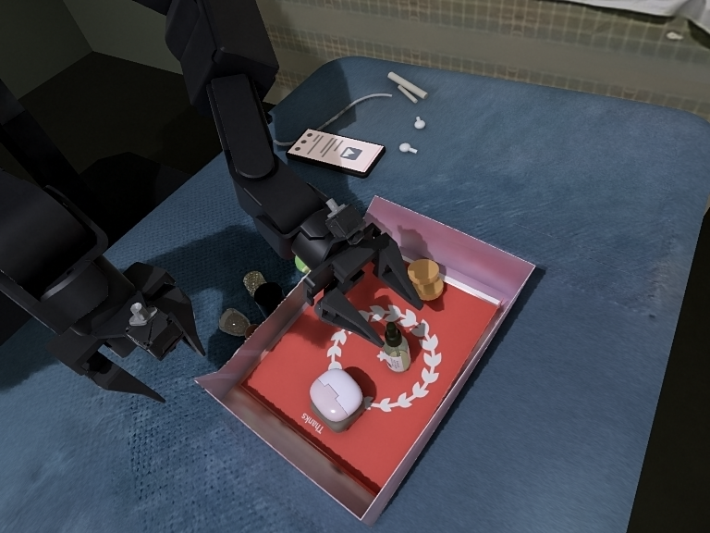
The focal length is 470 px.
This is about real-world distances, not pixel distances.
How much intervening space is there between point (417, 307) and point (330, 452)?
0.18 m

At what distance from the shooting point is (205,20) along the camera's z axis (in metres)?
0.56

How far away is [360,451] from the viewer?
494mm

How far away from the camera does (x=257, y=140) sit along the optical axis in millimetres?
533

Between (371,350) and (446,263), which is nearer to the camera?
(371,350)

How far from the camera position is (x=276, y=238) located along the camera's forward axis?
51.0cm

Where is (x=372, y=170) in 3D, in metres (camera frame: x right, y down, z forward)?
(0.027, -0.153, 0.759)

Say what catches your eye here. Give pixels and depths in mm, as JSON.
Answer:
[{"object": "tan round lid", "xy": [419, 277], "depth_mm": 578}, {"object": "small glass bottle", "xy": [397, 358], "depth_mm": 508}, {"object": "off-white rods", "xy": [412, 87], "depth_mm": 863}, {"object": "black cup", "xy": [275, 294], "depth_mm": 615}, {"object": "white earbud case", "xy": [327, 389], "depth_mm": 493}, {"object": "phone", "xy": [362, 158], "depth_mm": 769}]

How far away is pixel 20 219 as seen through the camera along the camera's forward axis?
1.067ft

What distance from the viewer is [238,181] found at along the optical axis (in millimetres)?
522

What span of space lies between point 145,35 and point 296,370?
1.93m

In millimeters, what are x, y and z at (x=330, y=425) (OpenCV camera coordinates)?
(-26, 166, 495)

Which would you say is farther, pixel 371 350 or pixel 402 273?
pixel 371 350

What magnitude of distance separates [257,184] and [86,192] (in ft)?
1.98

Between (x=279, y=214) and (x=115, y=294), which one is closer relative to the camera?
(x=115, y=294)

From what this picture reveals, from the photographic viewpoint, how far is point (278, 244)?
1.710 feet

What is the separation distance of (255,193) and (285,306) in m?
0.15

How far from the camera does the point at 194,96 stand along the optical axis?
589 millimetres
